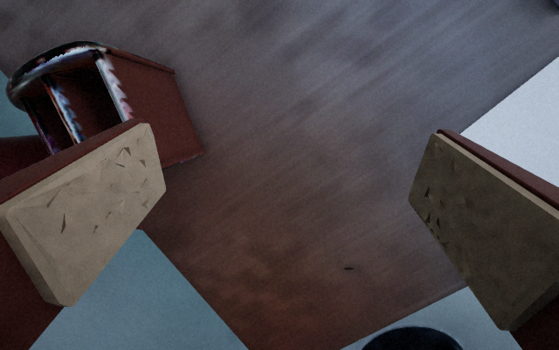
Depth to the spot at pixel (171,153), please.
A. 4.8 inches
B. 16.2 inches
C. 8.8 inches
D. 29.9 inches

C

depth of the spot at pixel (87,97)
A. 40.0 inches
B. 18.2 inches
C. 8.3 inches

C

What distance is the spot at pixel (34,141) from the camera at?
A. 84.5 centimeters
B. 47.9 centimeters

B

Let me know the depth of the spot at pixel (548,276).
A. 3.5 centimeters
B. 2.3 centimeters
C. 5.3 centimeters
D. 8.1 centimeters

A

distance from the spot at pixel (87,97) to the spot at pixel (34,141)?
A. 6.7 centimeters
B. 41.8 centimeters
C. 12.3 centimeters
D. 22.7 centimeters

B

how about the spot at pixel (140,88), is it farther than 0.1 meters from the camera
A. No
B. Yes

B

